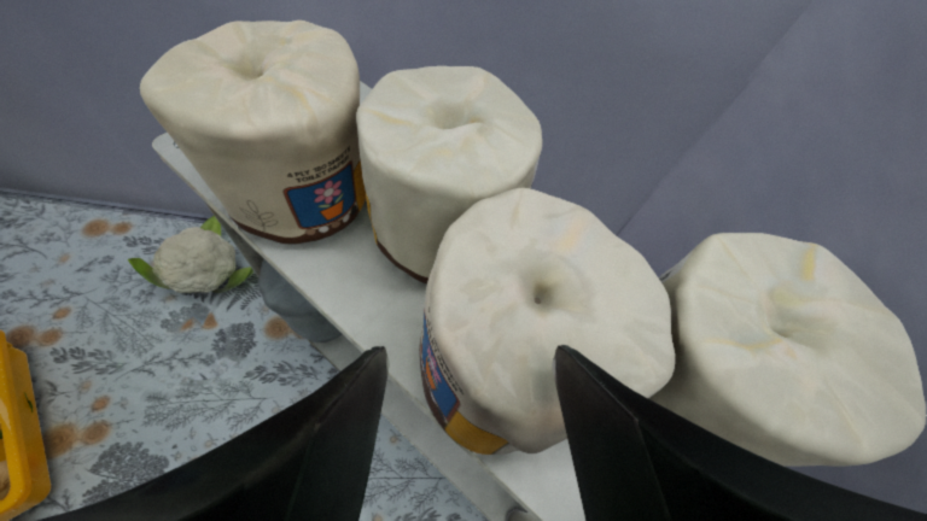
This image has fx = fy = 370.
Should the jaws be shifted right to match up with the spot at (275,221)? no
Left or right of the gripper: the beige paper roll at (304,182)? left
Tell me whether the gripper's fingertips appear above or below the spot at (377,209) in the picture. below
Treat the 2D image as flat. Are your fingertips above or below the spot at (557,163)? below
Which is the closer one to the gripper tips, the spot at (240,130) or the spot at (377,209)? spot at (377,209)
